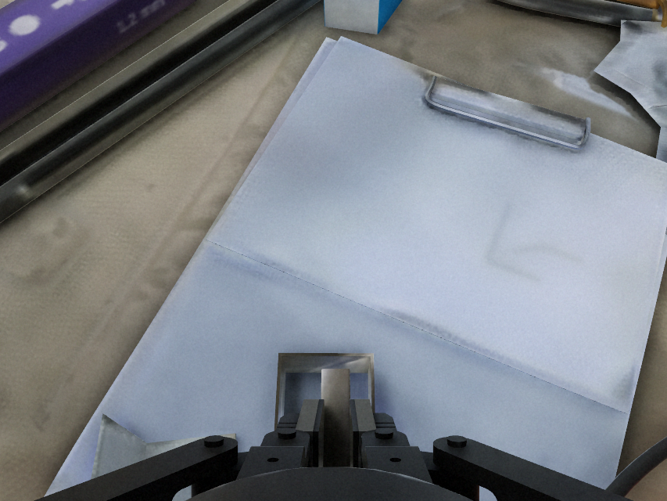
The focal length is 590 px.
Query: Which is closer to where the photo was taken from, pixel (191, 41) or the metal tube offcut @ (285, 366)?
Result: The metal tube offcut @ (285, 366).
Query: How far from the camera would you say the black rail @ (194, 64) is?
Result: 363 millimetres.
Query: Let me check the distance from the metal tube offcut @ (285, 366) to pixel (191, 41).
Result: 224 millimetres.
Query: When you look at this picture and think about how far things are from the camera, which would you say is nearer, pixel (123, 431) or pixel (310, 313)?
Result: Pixel (123, 431).
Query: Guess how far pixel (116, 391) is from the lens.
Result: 267 millimetres.
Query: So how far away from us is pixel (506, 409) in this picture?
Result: 263 millimetres.
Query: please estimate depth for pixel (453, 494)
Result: 67 millimetres.
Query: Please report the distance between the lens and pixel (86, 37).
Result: 363 millimetres.
